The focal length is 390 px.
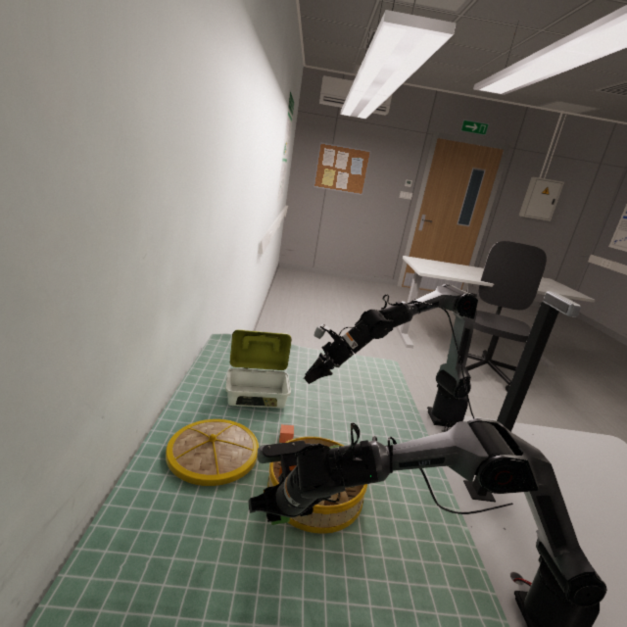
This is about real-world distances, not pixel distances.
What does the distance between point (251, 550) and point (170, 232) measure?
2.387 ft

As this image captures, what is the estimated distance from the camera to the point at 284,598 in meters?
0.662

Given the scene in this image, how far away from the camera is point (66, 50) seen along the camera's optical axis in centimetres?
49.4

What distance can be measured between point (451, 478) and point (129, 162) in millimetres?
1023

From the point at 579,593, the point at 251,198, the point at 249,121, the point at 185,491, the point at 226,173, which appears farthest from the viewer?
the point at 251,198

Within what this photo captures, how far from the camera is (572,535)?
607 mm

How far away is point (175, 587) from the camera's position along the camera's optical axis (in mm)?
652

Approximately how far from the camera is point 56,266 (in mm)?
538

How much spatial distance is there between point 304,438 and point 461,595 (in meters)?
0.434

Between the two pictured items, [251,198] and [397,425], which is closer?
[397,425]

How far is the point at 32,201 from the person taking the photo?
47.4 centimetres

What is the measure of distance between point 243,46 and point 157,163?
93.5 centimetres

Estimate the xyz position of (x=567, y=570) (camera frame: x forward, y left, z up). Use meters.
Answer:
(0.606, -0.392, -0.397)

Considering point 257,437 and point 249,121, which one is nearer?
point 257,437

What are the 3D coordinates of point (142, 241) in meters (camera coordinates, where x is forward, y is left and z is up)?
(0.813, 0.354, 0.149)

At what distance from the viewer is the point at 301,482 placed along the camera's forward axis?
55.8 cm

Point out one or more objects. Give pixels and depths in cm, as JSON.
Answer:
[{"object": "woven bamboo steamer lid", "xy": [214, 451], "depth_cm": 91.3}, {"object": "storage box", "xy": [247, 353], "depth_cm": 124.4}]

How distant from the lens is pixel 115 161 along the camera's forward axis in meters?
0.654
